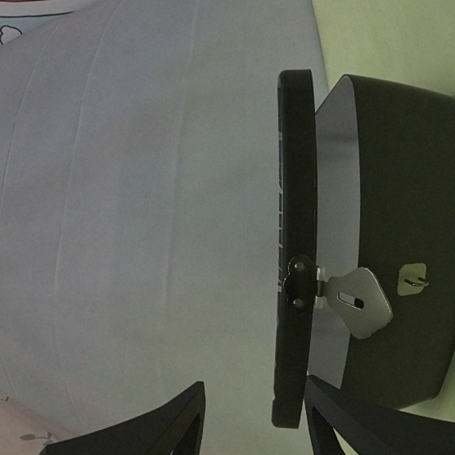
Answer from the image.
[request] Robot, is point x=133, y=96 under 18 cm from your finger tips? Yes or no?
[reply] no
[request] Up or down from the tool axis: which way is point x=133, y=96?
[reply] up
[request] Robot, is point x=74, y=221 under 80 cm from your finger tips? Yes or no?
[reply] yes
